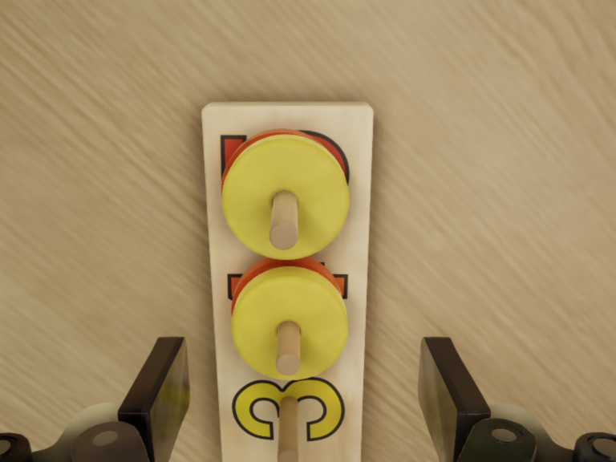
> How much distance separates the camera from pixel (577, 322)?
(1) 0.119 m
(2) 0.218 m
2
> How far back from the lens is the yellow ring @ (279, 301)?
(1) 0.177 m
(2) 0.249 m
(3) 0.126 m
1
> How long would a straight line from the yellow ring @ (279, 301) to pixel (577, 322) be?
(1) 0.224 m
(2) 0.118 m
2
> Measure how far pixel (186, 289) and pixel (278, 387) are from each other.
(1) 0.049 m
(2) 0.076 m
1
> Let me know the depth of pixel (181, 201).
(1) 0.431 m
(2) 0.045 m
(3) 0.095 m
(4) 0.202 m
4
